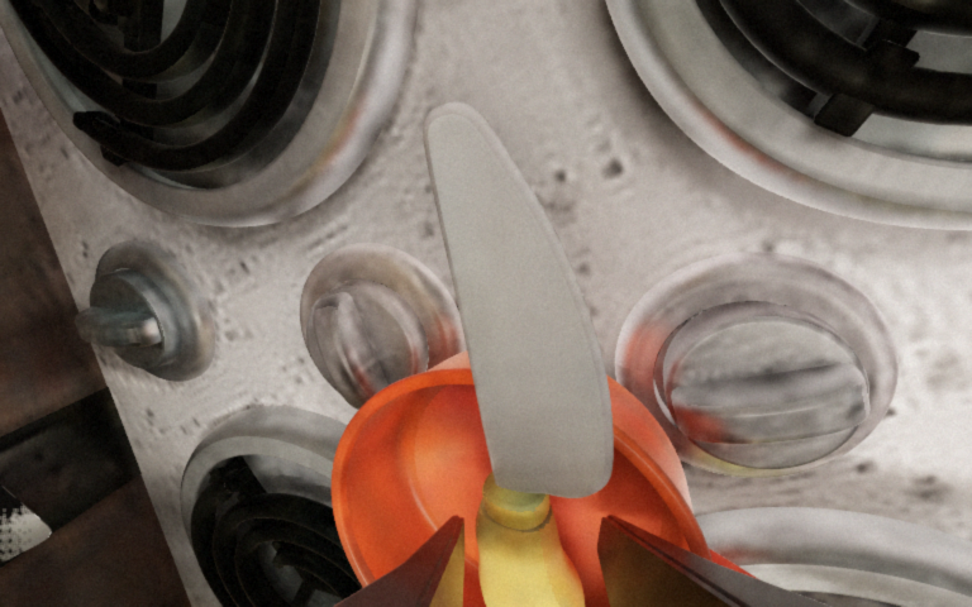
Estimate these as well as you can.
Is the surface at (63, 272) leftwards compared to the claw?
Yep.

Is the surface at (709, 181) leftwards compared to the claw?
Nope.

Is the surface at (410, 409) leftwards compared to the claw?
Yep.

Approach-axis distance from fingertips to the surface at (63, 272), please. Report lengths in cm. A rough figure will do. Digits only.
9

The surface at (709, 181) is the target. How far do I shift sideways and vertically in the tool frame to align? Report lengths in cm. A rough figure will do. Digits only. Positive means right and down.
[4, -7]

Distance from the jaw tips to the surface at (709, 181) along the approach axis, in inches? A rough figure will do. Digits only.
1

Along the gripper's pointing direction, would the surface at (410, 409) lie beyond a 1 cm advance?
Yep.

